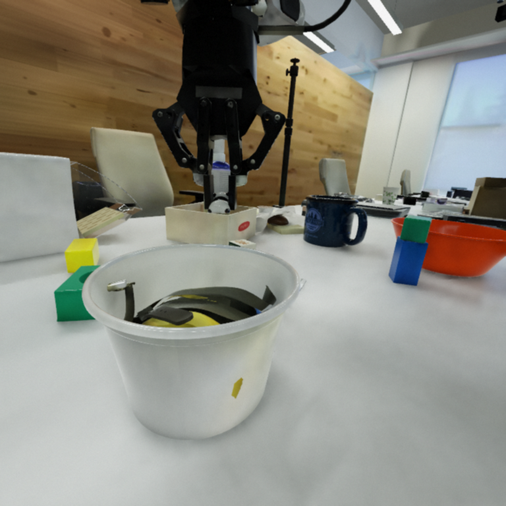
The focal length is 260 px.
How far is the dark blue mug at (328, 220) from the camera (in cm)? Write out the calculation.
Physical size ≈ 11.9 cm
Endpoints: (305, 219), (367, 224)
Size in the image = √((367 - 305)² + (224 - 219)²) = 62 px
Depth = focal length · physical size / size in the image = 260 · 11.9 / 62 = 49.9 cm
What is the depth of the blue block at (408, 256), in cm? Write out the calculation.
Physical size ≈ 5.9 cm
Endpoints: (402, 283), (412, 241)
Size in the image = √((412 - 402)² + (283 - 241)²) = 43 px
Depth = focal length · physical size / size in the image = 260 · 5.9 / 43 = 35.7 cm
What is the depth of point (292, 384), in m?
0.174
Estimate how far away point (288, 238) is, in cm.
56.4
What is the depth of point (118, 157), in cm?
151.0
